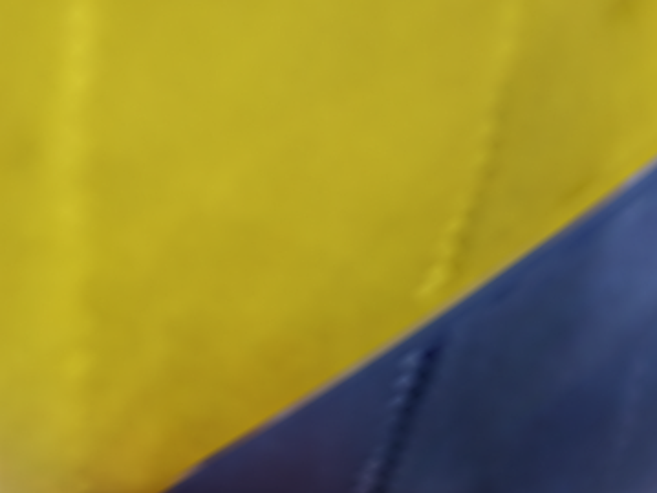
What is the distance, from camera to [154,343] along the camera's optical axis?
0.063 m

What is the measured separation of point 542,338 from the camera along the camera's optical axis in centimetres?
7.2

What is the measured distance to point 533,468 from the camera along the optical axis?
82 millimetres

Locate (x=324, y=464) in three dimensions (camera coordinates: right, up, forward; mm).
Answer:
(0, -27, 75)

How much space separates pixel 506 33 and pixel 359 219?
23mm

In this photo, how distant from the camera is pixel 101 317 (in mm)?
61

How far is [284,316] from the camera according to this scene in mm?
64

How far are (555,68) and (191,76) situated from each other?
1.35 inches

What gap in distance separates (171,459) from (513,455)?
0.149 ft

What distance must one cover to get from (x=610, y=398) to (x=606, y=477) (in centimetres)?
1.7

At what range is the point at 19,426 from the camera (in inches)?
2.56

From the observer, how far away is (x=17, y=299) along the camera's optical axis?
0.058 meters

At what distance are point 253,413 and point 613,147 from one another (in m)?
0.049

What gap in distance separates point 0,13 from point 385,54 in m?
0.034

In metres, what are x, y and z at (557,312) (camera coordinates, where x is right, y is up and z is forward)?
(0.027, -0.007, 0.071)

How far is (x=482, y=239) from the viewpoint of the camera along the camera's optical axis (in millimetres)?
65

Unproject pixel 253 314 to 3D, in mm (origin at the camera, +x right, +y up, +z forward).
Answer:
(-8, -7, 64)

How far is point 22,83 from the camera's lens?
0.049 meters
